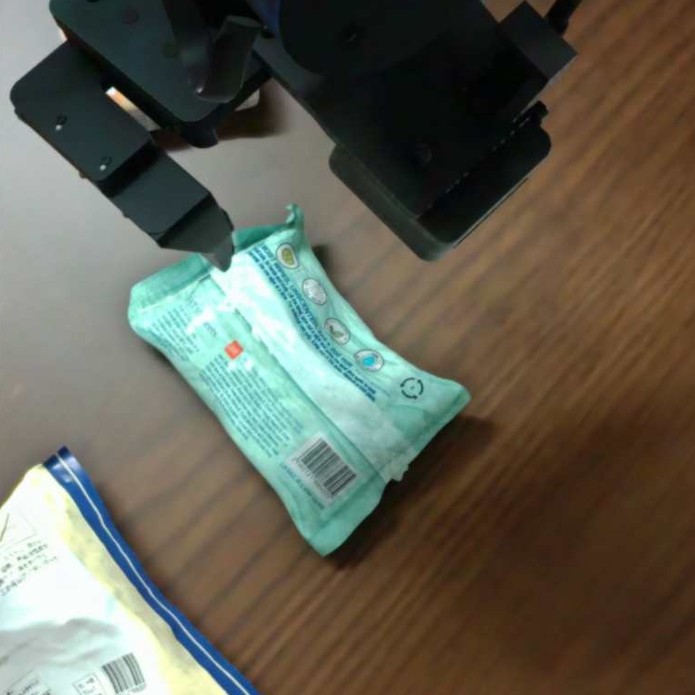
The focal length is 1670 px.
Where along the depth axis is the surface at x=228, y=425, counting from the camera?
About 635 millimeters from the camera.
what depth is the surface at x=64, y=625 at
587 millimeters.
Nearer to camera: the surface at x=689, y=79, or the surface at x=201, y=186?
The surface at x=201, y=186, by the look of it.
